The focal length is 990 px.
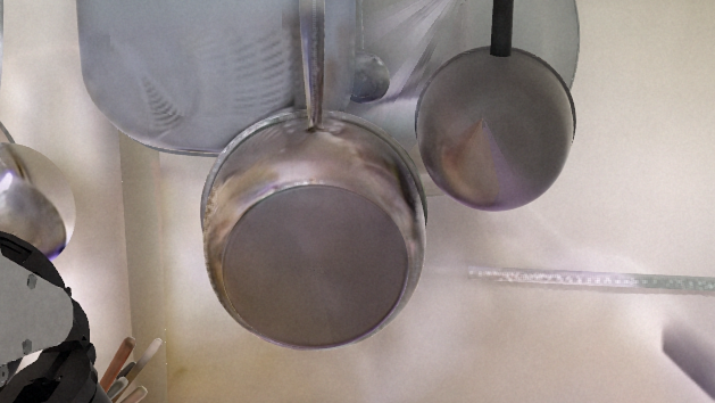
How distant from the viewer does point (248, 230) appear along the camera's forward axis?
25.23 inches

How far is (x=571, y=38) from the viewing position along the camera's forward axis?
81.7cm

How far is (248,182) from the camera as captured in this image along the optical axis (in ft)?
2.105

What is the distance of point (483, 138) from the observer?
668mm

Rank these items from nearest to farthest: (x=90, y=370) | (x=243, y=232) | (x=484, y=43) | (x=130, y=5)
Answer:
1. (x=90, y=370)
2. (x=243, y=232)
3. (x=130, y=5)
4. (x=484, y=43)

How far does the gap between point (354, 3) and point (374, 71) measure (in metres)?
0.056

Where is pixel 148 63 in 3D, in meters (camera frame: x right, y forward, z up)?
(-0.148, 0.700, 0.098)

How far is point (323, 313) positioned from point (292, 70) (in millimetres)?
170

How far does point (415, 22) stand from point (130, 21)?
0.721 ft

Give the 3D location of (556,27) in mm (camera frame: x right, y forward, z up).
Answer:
(160, 797, 140)

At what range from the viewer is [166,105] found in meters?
0.707

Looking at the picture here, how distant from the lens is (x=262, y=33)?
0.685 m

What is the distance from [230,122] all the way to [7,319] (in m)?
0.292

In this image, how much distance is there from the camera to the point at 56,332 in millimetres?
474

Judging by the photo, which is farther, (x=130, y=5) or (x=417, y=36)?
(x=417, y=36)

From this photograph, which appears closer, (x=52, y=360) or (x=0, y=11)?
(x=52, y=360)

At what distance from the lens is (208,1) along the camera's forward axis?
683 millimetres
